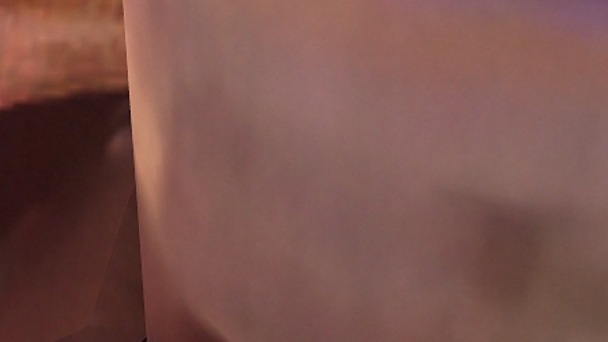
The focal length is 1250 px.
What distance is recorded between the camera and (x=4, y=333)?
20.2 cm

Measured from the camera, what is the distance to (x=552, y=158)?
9.3 cm

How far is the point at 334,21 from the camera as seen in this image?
0.308ft

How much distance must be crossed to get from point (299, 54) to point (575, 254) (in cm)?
2.7

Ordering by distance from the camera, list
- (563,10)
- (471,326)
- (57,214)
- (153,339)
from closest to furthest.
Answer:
(563,10) < (471,326) < (153,339) < (57,214)

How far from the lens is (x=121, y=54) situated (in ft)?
0.786

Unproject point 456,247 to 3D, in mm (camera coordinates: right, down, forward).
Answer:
(12, 6, 102)

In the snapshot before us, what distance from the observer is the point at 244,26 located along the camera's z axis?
3.98 inches

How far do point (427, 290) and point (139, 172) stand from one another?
0.045 metres

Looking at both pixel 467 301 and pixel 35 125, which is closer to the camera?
pixel 467 301

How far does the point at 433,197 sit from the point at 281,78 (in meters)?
0.015

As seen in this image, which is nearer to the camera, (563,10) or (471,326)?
(563,10)

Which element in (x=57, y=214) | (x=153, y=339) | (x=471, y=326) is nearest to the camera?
(x=471, y=326)

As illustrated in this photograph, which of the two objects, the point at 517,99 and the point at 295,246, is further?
the point at 295,246

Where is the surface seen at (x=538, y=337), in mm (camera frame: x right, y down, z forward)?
(20, 14, 105)

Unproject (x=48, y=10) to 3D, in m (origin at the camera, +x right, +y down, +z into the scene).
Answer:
(-0.051, -0.032, 0.253)

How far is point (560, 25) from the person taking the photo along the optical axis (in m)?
0.086

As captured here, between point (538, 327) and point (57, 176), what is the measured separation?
0.445 feet

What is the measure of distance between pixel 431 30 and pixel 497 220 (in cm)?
1.7

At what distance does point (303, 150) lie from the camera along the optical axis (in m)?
0.104

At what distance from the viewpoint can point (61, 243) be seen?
212 mm

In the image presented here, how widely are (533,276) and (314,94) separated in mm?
23

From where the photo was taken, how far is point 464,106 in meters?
0.093
